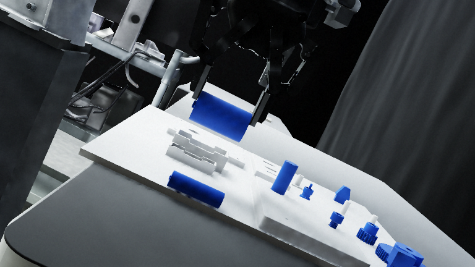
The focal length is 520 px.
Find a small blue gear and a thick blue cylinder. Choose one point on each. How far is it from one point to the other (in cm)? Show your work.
Small blue gear: pixel (370, 231), depth ≈ 59.8 cm
Thick blue cylinder: pixel (207, 115), depth ≈ 52.5 cm
Gap across the image ≈ 22.6 cm
Depth gap = 59.8 - 52.5 = 7.3 cm
Total distance = √(gap across the image² + depth gap²) = √(22.6² + 7.3²) = 23.7 cm
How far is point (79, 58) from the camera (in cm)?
108.4
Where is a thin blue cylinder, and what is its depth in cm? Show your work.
Location: (190, 188)
Opposite edges: (169, 177), (222, 201)
Apparent size = √((222 - 169)² + (201 - 177)²) = 58 px
Real size ≈ 5.0 cm
Distance from the camera = focal length × real size / apparent size = 520 × 5.0 / 58 = 44.8 cm
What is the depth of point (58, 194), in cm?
34.1
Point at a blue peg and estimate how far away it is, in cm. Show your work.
Location: (278, 185)
Opposite edges: (276, 192), (292, 162)
Apparent size = √((292 - 276)² + (192 - 162)²) = 34 px
Real size ≈ 3.7 cm
Distance from the camera = focal length × real size / apparent size = 520 × 3.7 / 34 = 56.6 cm
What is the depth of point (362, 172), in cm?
144.0
